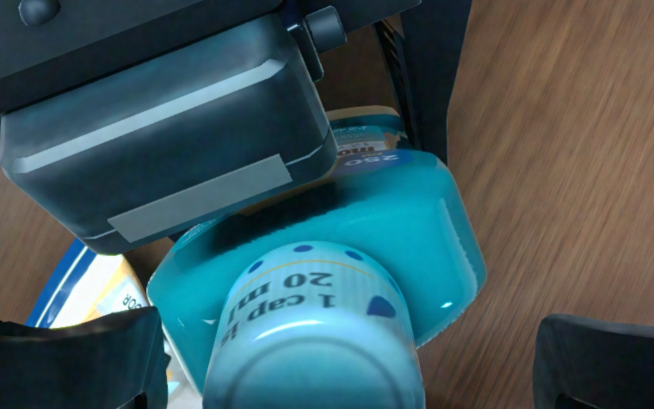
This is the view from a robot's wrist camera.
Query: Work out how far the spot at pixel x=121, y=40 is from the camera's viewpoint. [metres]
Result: The camera is 0.087 m from the spot at pixel x=121, y=40.
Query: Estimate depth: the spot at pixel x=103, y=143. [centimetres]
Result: 8.5 cm.
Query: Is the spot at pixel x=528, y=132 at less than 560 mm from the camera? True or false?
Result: true
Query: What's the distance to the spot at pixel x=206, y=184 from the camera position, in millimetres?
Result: 95 mm.
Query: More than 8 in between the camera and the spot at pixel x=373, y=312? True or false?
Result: false
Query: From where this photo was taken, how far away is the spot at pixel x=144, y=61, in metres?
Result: Somewhere near 0.091 m.
